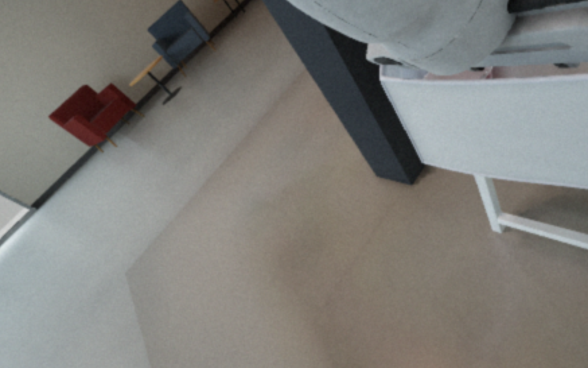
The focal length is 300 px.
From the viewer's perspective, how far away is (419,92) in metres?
0.333

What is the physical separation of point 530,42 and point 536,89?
4.7cm

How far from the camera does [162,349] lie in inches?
43.33

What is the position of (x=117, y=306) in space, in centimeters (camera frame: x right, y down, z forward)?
(-85.5, 59.8, 149.4)

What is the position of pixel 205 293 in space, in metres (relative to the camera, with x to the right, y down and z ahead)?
(-0.337, 0.419, 1.158)

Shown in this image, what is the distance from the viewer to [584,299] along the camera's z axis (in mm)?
504

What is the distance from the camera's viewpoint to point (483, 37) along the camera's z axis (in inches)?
8.07

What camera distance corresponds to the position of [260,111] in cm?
202.6

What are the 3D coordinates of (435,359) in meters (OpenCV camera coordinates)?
(0.289, 0.355, 0.585)

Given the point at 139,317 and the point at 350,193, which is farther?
the point at 139,317

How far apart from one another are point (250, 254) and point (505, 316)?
0.820 metres

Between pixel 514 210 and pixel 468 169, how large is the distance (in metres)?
0.389

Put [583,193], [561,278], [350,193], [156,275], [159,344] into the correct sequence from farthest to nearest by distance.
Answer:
[156,275]
[159,344]
[350,193]
[583,193]
[561,278]

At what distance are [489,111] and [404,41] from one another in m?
0.151

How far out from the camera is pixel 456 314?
610 mm

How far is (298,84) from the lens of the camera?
1.937 metres

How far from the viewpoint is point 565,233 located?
52.7 cm

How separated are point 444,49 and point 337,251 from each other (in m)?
0.761

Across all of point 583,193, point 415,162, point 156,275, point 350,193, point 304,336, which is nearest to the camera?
point 583,193

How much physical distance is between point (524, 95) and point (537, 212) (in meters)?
0.539

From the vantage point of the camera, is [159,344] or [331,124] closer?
[159,344]

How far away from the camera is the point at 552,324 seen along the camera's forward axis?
0.511 meters

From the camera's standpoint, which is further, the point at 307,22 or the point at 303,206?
the point at 303,206
